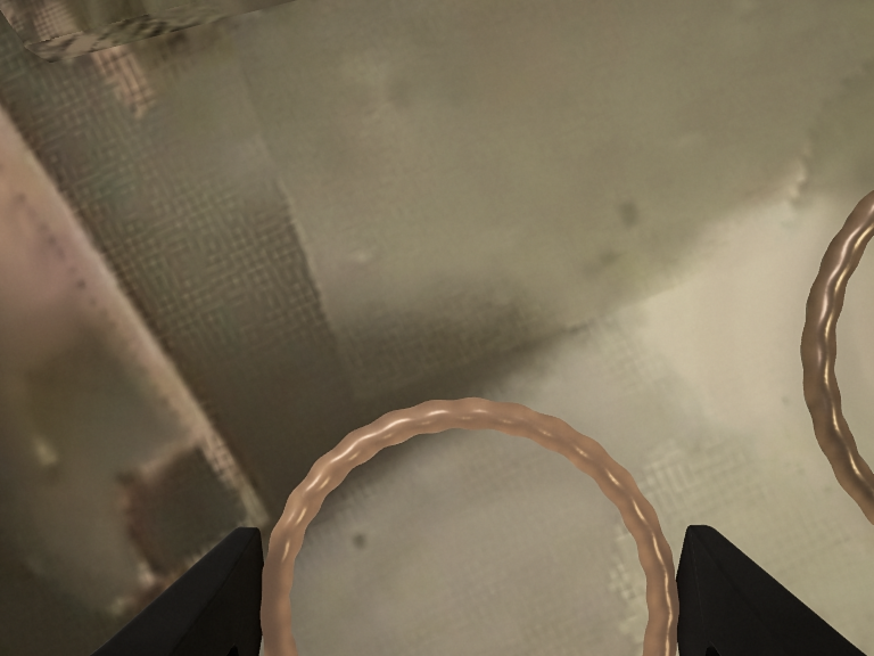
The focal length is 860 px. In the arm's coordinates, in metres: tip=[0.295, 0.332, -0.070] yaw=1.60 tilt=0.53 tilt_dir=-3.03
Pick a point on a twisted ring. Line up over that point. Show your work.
Twisted ring: at (819, 384)
Where the gripper would land: (473, 532)
Gap right in the image ~ 0.045 m
Gap up in the image ~ 0.025 m
Image right, in the arm's axes = (cos(yaw), sin(yaw)) = (cos(1.60), sin(1.60)) = (-0.029, 1.000)
Image up, in the arm's axes = (-sin(yaw), cos(yaw)) = (-1.000, -0.029)
Move = gap right * image right + gap up * image up = 0.045 * (-0.029, 1.000) + 0.025 * (-1.000, -0.029) = (-0.026, 0.044) m
Target = tip + move = (0.295, 0.332) + (-0.026, 0.044) = (0.269, 0.376) m
Distance to move = sqrt((-0.026)**2 + 0.044**2) = 0.051 m
Lined up already (within 0.02 m)? 0.051 >= 0.02, so no
